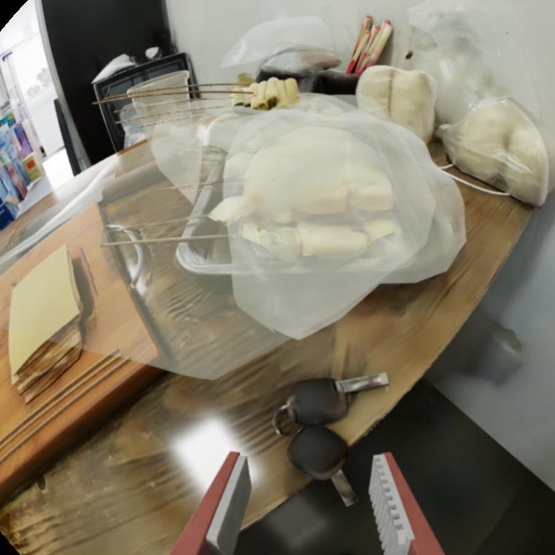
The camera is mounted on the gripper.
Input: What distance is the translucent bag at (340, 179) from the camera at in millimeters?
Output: about 91 millimeters
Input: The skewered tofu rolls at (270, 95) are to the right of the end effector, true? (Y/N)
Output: N
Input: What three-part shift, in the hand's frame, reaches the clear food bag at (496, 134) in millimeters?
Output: 219 millimeters to the right, 241 millimeters up and 174 millimeters forward
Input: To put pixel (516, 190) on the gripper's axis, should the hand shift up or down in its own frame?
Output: up
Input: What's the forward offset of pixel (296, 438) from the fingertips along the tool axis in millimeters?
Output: about 40 millimeters
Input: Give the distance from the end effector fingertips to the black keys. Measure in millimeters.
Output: about 37 millimeters
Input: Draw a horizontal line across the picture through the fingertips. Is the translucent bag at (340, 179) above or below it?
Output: above
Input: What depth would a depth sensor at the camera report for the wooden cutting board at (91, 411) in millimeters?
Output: about 117 millimeters
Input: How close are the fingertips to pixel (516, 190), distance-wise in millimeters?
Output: about 368 millimeters
